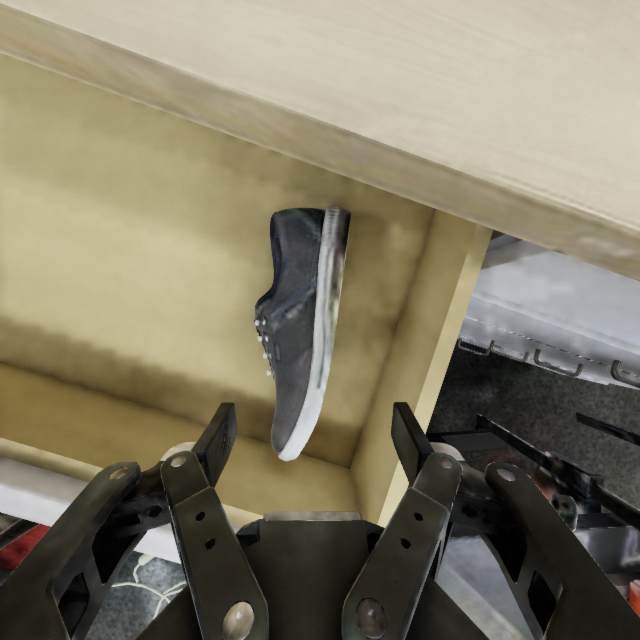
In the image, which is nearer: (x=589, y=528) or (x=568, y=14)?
(x=568, y=14)

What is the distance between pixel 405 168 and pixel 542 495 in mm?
146

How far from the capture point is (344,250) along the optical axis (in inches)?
8.50

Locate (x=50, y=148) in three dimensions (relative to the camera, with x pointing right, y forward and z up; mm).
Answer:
(-286, 272, 182)

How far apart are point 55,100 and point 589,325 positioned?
65.1 centimetres

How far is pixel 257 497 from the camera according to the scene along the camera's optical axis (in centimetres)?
20.5

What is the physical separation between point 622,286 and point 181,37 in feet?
1.042

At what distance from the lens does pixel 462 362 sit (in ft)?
3.309

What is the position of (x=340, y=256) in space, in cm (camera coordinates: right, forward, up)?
(1.7, 21.4, 5.3)

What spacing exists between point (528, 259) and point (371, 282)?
0.136m

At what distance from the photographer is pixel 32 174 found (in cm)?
27.2

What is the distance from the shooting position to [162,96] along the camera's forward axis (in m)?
0.141

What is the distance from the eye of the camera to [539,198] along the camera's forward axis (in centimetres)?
12.5

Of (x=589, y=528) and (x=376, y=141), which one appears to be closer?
(x=376, y=141)

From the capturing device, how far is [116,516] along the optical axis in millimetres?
88

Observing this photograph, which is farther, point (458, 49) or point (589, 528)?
point (589, 528)

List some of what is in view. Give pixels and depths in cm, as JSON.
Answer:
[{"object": "drawer", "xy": [493, 313], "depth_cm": 37.5}, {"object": "shoe", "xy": [301, 237], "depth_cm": 22.8}]

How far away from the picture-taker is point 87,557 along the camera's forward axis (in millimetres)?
71
